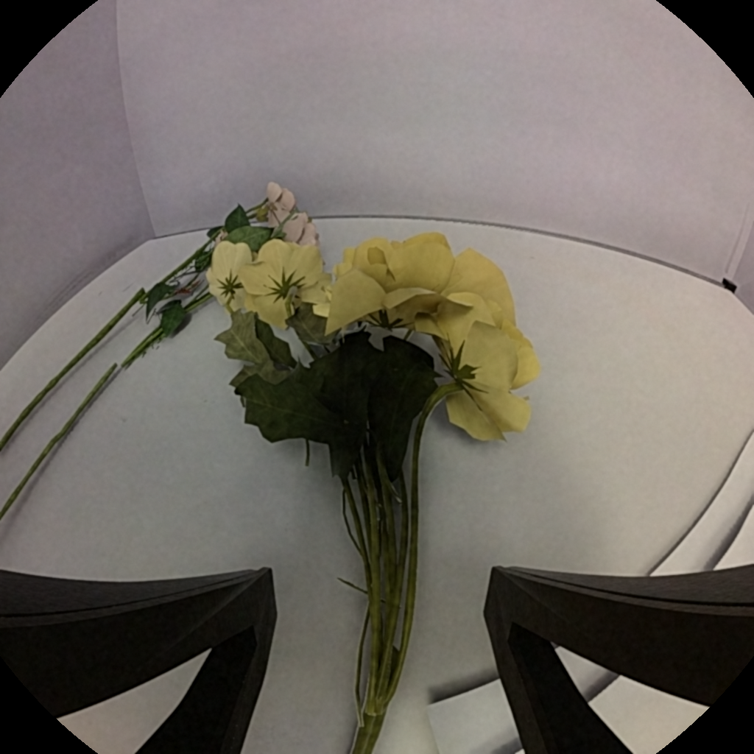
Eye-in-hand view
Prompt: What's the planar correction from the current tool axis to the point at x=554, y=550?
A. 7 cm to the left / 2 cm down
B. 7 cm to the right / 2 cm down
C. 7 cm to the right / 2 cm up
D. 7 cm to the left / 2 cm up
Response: B. 7 cm to the right / 2 cm down

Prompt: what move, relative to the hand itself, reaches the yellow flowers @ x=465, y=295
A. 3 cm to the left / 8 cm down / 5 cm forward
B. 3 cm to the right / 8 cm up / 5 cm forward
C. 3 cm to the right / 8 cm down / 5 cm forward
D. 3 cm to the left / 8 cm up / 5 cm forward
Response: B. 3 cm to the right / 8 cm up / 5 cm forward

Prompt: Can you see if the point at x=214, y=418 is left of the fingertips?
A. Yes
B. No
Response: A. Yes

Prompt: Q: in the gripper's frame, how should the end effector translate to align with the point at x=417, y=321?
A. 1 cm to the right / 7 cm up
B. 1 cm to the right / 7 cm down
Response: A. 1 cm to the right / 7 cm up

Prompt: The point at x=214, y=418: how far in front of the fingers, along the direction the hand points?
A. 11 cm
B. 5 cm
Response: A. 11 cm

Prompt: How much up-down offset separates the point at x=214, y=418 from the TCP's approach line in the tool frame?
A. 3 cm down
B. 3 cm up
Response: B. 3 cm up

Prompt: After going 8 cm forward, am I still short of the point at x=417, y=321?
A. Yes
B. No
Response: B. No

